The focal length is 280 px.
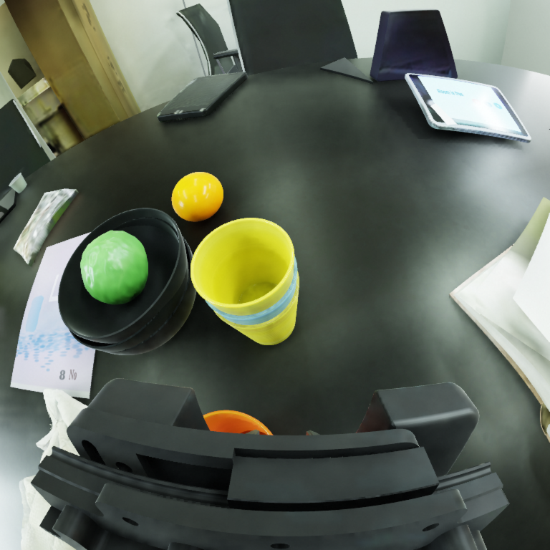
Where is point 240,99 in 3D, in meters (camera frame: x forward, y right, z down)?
(0.634, -0.090, -0.454)

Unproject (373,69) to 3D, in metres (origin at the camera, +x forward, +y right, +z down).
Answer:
(0.589, 0.265, -0.554)

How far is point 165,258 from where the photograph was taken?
32.6 cm

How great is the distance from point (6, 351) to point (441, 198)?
2.590ft

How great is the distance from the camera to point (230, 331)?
1.003ft

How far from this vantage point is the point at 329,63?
2.370 ft

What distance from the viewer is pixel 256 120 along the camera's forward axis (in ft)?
1.802

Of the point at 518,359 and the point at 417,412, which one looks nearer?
the point at 417,412

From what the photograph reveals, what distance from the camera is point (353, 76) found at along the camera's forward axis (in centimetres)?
62.1

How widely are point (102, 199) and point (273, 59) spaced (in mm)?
869

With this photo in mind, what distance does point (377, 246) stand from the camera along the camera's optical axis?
331 millimetres

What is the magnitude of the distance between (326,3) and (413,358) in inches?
47.35

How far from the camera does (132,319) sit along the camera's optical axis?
289mm

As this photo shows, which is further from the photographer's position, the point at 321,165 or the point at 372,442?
the point at 321,165

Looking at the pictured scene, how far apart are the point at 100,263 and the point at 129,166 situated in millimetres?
421

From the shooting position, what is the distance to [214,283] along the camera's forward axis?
23.5 centimetres

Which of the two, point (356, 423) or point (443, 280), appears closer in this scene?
point (356, 423)
